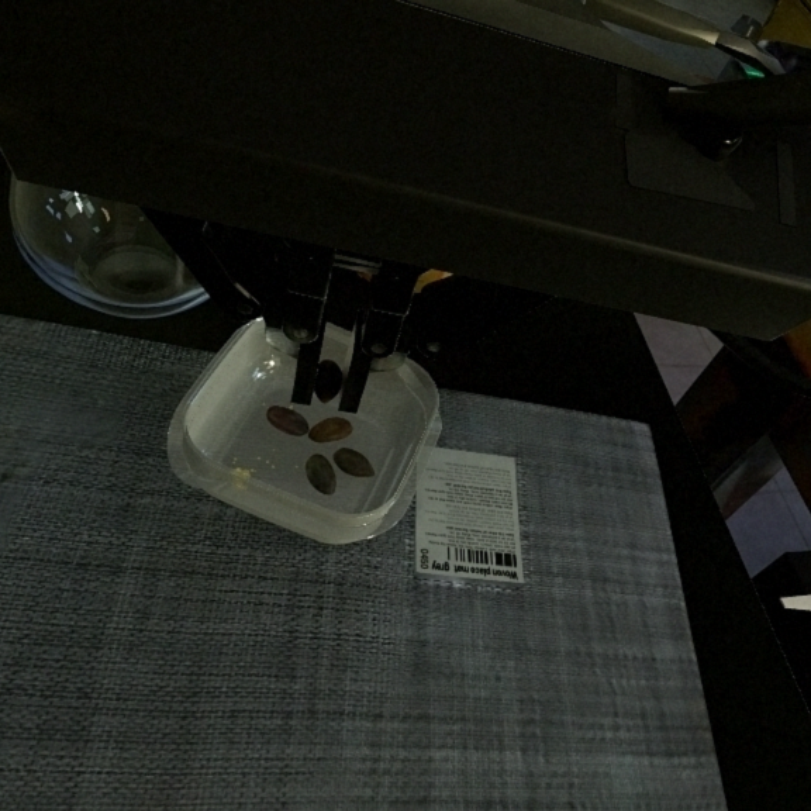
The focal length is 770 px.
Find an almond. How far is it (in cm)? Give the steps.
Pixel: (320, 476)
Endpoints: (311, 454), (331, 495)
Size in the image = sqrt((331 - 311)^2 + (495 - 454)^2) = 46 px
Actual size ≈ 1.9 cm
Depth = focal length * actual size / size in the image = 770 * 1.9 / 46 = 31.8 cm
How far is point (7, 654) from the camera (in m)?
0.24
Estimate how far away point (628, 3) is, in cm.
18.4
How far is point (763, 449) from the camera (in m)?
0.61
